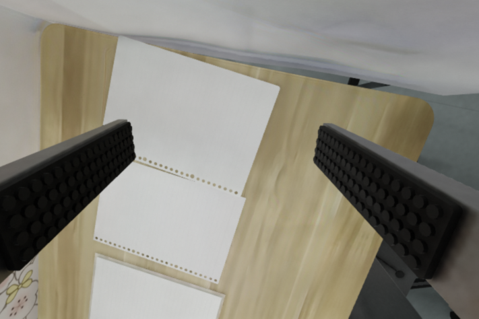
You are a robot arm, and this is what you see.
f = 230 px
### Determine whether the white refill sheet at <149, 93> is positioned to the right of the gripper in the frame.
no

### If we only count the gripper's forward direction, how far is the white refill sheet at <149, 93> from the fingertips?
23.9 cm

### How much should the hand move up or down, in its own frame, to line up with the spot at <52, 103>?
2.0 cm down

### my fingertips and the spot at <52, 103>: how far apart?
39.6 cm

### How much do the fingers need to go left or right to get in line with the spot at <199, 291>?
4.9 cm to the left

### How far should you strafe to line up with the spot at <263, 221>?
6.0 cm to the right

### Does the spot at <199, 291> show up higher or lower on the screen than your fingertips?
lower

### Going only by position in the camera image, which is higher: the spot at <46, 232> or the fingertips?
the fingertips

